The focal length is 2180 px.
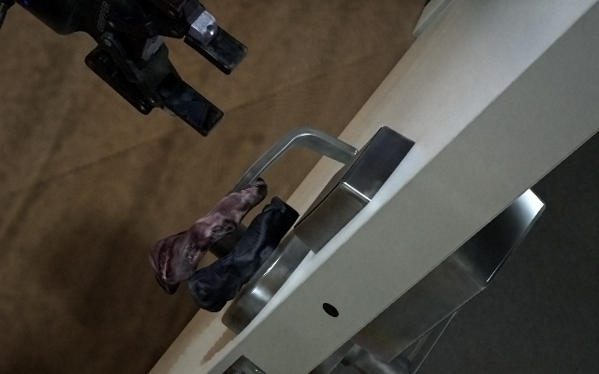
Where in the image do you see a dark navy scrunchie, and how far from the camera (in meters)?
(239, 264), 1.396 meters

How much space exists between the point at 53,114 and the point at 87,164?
6.9 cm

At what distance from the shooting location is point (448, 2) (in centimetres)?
258.1

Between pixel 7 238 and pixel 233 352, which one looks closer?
pixel 233 352

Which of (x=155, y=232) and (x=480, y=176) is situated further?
(x=155, y=232)

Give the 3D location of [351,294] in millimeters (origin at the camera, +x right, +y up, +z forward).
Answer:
(29, -61, 1234)

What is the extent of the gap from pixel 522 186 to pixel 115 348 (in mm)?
1399

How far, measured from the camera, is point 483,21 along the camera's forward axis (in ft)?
5.180

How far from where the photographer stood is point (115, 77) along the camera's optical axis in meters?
1.522

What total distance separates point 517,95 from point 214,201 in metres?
1.520

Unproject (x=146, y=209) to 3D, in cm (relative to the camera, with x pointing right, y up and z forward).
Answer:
(-17.4, -2.6, 247.5)

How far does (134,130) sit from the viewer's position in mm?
2505

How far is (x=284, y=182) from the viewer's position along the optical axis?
100.21 inches

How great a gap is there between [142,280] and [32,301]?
0.130 m

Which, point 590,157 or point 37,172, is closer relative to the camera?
point 37,172

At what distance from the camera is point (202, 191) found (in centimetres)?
250.7

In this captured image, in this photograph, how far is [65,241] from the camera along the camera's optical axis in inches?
95.65

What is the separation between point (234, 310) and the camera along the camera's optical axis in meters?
1.402
